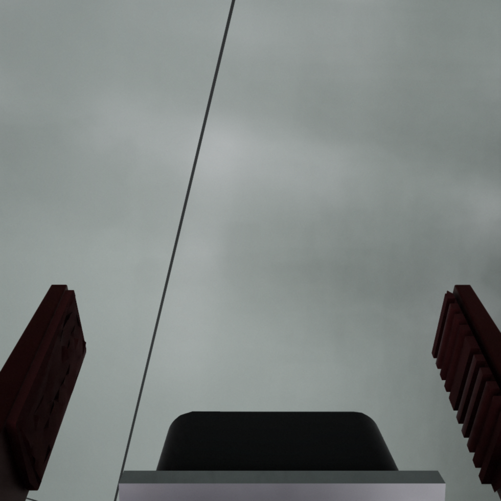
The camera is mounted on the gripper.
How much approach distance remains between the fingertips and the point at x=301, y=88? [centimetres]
34.7

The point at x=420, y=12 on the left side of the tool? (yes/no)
No

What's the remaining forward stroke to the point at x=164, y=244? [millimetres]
321

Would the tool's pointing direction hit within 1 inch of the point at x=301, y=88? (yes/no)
No

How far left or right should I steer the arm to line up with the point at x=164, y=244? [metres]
left: 0.080

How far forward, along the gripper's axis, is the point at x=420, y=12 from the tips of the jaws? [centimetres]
35.5

